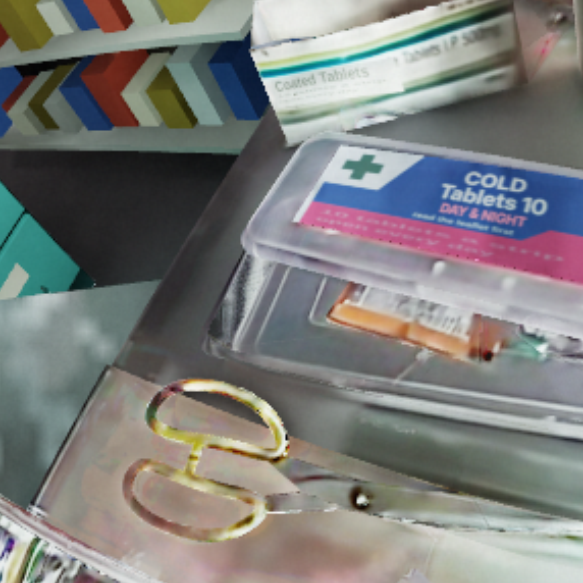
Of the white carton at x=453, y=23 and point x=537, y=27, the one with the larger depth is point x=537, y=27.
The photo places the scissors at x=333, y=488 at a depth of 24.7 cm.
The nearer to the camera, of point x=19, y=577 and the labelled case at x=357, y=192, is point x=19, y=577.
